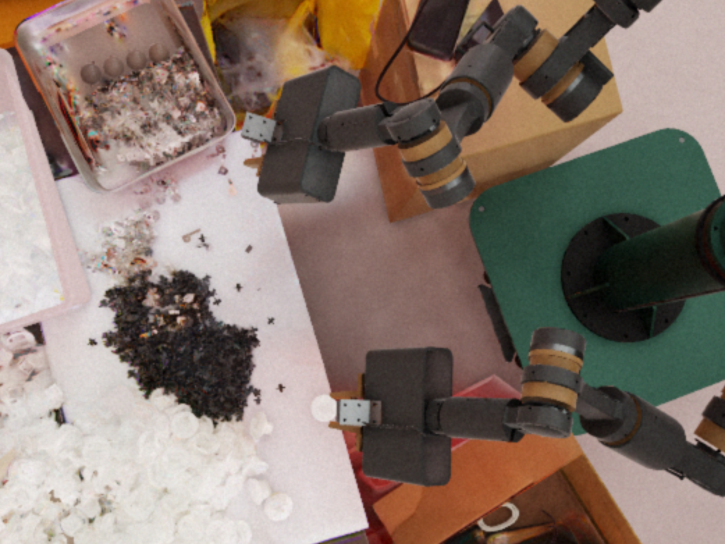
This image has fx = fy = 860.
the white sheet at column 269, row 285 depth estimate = 107.2cm
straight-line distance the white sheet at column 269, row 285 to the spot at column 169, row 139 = 21.8cm
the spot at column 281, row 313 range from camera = 107.0cm
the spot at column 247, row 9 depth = 178.5cm
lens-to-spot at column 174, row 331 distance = 104.2cm
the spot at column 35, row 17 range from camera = 104.2cm
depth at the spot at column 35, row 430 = 100.6cm
